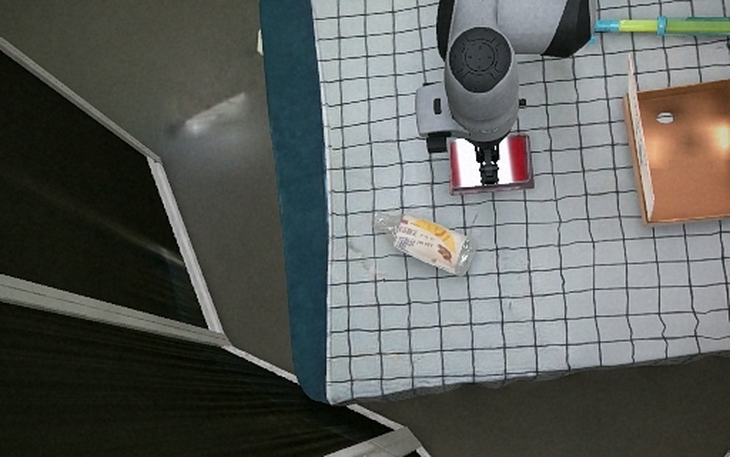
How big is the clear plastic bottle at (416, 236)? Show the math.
Actual span ≈ 16.9 cm
Opposite edges: (372, 218), (471, 260)
Span in the image = √((471 - 372)² + (260 - 218)²) = 108 px
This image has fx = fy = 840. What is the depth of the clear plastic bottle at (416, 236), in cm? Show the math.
Distance from the camera = focal length · actual span / span in the image = 840 · 16.9 / 108 = 131.4 cm
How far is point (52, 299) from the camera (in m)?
1.185
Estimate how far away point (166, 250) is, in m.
1.876
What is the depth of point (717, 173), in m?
1.271
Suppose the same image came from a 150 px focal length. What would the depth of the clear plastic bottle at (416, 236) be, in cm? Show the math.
Distance from the camera = focal length · actual span / span in the image = 150 · 16.9 / 108 = 23.5 cm
